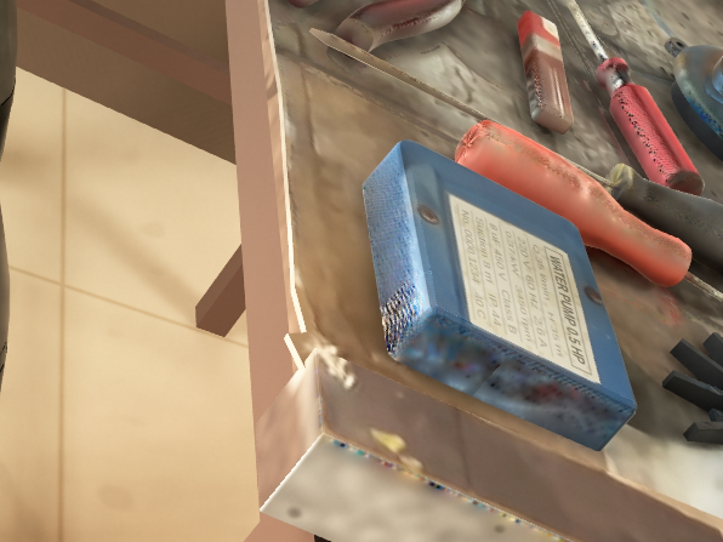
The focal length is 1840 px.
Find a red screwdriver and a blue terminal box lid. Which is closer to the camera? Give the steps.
Red screwdriver: at (626, 104), depth ≈ 81.2 cm
Blue terminal box lid: at (519, 269), depth ≈ 62.2 cm
Compare the depths: 62.2 < 81.2
Closer to the camera: blue terminal box lid
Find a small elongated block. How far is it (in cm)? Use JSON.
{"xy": [558, 118], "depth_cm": 77.2}
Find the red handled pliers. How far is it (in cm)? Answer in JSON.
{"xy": [433, 7], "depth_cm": 76.7}
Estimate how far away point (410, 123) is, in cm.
71.6
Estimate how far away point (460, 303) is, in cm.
58.3
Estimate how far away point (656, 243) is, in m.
0.71
